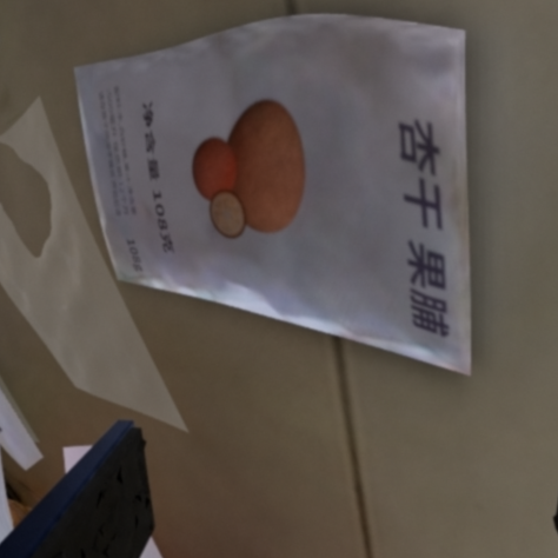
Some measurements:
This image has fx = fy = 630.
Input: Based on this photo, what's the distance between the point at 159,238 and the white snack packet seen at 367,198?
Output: ~12.3 cm.
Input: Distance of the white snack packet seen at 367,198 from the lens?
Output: ~19.4 cm.
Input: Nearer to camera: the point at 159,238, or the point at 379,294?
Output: The point at 379,294.
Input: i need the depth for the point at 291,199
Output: ~21.9 cm.
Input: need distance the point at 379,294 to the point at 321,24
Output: ~9.2 cm.
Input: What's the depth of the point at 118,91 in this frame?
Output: ~26.8 cm.
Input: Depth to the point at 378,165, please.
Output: ~18.5 cm.
